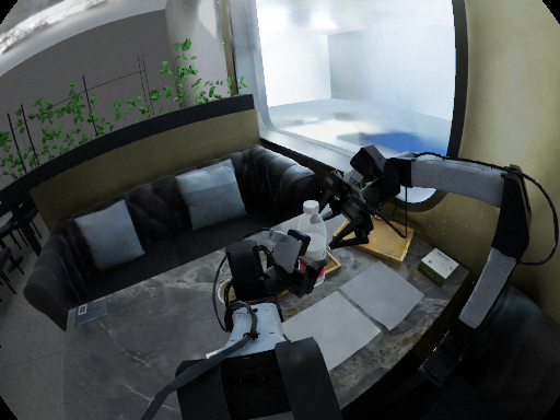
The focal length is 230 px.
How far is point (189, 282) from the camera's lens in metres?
0.74

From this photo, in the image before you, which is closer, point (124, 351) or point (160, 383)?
point (160, 383)

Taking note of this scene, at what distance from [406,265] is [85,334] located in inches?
45.81

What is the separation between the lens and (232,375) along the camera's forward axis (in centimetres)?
12.6

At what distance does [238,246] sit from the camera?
1.258 feet

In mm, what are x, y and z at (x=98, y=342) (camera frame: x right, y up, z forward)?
(-597, -438, 507)

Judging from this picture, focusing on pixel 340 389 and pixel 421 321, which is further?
pixel 421 321

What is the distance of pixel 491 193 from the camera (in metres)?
0.25

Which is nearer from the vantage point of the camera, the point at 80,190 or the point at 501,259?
the point at 501,259

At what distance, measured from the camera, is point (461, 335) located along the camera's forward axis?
334 mm

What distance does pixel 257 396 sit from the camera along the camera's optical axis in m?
0.12

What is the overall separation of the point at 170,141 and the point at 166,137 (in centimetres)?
4.0

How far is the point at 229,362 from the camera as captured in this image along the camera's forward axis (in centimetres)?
12.8

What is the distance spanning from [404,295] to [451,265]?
0.20 metres

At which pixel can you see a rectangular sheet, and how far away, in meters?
(375, 293), 0.633 meters

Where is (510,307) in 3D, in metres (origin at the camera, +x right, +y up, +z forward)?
(0.674, -0.287, 0.391)

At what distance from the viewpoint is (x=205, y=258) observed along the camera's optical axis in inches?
33.25

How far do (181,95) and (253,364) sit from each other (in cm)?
175.1
